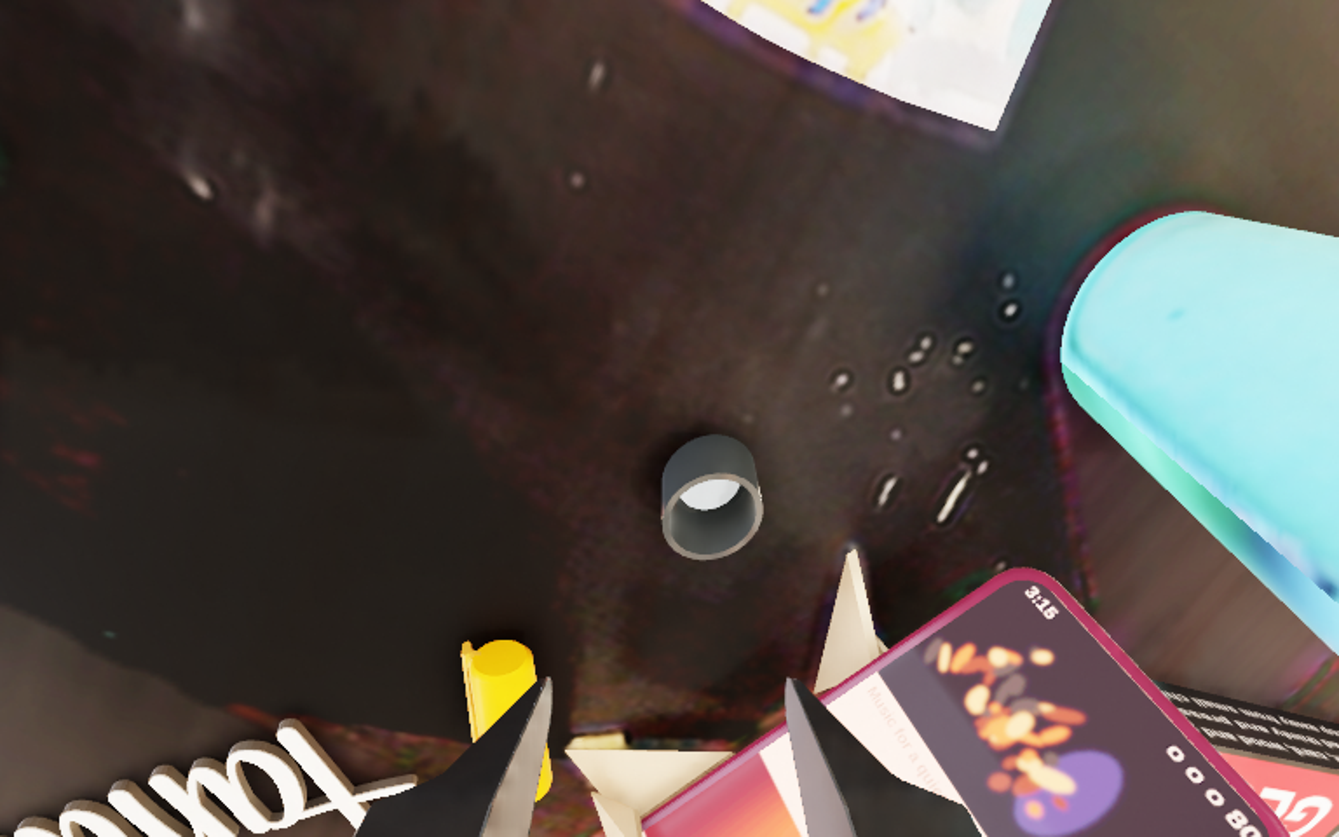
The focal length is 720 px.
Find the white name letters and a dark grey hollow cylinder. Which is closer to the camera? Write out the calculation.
White name letters: pixel (288, 778), depth ≈ 19.3 cm
Dark grey hollow cylinder: pixel (694, 478), depth ≈ 16.1 cm
Compare the depths: 16.1 < 19.3
Closer to the camera: dark grey hollow cylinder
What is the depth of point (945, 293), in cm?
17.2
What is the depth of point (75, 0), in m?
0.118
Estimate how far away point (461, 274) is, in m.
0.149
